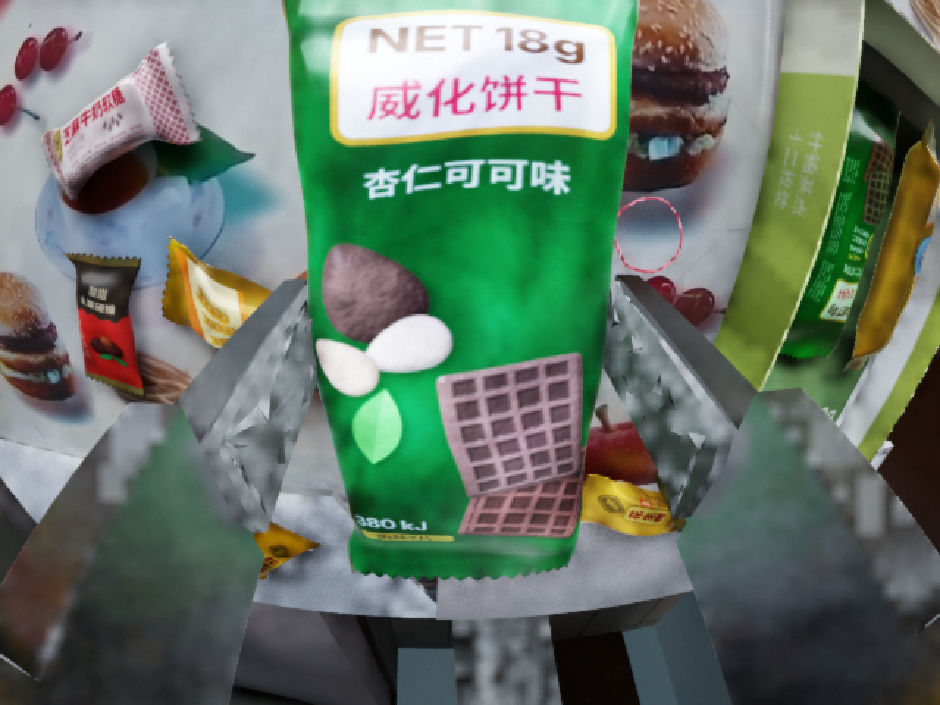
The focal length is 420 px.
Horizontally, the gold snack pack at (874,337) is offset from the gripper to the right.
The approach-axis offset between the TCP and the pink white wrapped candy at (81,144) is 2.2 inches.
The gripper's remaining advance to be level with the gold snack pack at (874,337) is 2.1 inches.
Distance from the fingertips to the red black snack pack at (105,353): 7.0 inches.
